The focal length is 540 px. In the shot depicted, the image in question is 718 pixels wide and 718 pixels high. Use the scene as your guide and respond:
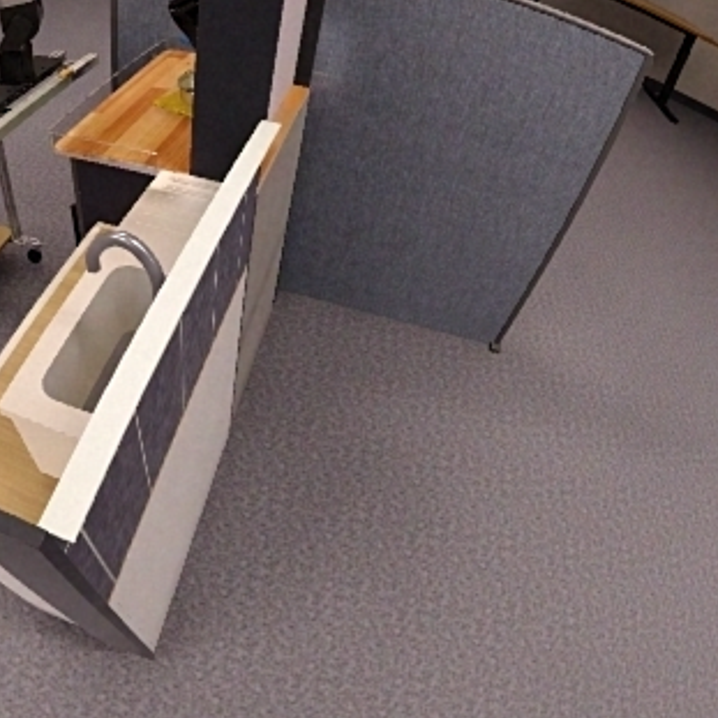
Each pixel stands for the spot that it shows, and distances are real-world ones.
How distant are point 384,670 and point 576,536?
1.716 ft

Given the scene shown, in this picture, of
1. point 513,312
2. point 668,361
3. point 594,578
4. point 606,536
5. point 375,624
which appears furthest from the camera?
point 668,361

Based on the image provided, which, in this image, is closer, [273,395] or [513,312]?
[273,395]

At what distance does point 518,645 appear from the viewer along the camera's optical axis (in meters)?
0.934

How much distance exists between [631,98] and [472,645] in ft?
3.480

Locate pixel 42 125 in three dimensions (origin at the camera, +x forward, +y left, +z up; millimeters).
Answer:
(1577, 1146, 831)

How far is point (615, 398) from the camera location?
1.400 meters

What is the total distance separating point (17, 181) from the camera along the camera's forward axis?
4.498ft

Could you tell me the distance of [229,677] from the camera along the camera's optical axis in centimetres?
78.8

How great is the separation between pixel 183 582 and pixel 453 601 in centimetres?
50.3

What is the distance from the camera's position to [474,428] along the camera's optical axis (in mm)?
1232

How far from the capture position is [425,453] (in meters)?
1.161

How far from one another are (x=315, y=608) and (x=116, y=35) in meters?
1.165

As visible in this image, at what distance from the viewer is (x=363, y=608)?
92.3cm

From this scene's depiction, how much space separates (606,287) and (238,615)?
1.515 m

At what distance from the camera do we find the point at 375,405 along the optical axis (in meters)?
1.208

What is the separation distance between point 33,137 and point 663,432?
224.7 cm

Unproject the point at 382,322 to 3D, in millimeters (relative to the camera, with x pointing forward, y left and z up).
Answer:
(1369, -59, 94)

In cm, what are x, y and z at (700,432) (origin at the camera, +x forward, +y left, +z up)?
(139.7, -103.1, -25.1)

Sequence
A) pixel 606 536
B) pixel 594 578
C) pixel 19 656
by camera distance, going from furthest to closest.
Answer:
pixel 606 536 > pixel 594 578 > pixel 19 656

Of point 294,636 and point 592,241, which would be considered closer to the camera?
point 294,636

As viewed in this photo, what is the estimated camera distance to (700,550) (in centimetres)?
114.6
